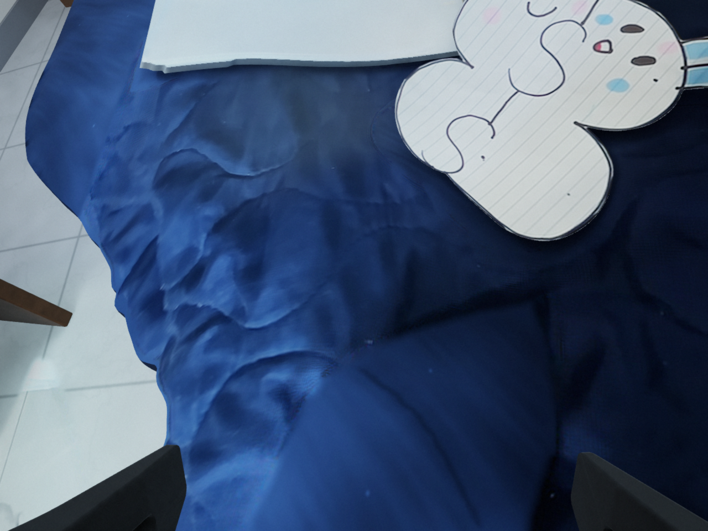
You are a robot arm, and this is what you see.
Estimate the distance from the camera to the surface at 178,33. In mm, please. Return JSON.
Answer:
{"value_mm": 323}
From the camera, how far is the surface at 534,326 (mm)? Return JSON.
Answer:
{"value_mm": 218}
Find the depth of the surface at 510,147. In mm, please. Return JSON.
Answer:
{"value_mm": 256}
Could you estimate how far the surface at 482,490 is from the camera (mm)? Return JSON.
Answer:
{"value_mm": 198}
Relative to the camera, is the surface at 529,198 nearer than the surface at 291,170? Return JSON.
Answer:
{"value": true}
In this picture, how far from the camera is the surface at 699,333 (mm)? Return JSON.
Answer:
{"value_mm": 200}
